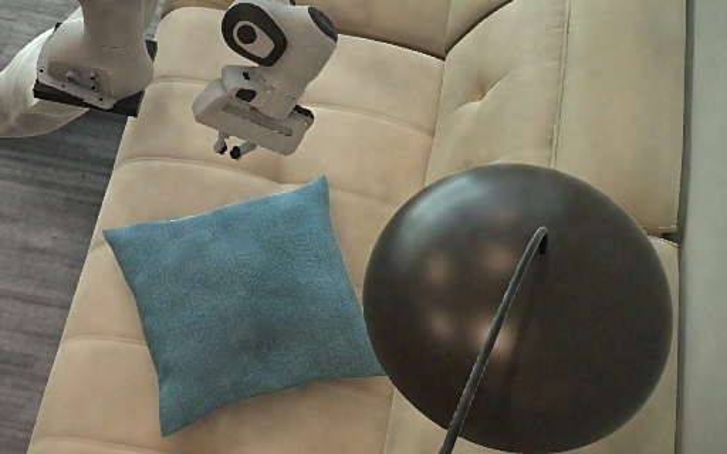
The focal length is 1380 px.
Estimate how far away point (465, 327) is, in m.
1.554
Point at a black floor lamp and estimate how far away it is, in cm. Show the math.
Pixel: (527, 346)
Edge pixels: (363, 308), (672, 308)
Size in the image = 672 - 363 = 309 px
True size ≈ 36.5 cm
Distance from the camera = focal length · true size / size in the image = 1380 · 36.5 / 309 = 163.0 cm
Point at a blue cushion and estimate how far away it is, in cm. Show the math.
Pixel: (246, 267)
Edge pixels: (142, 331), (348, 273)
Size in the image = √((348 - 142)² + (331 - 273)²) = 214 px
True size ≈ 37.7 cm
Distance from the camera = focal length · true size / size in the image = 1380 · 37.7 / 214 = 243.1 cm
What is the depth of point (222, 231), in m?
2.447
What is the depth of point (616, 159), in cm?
228.7
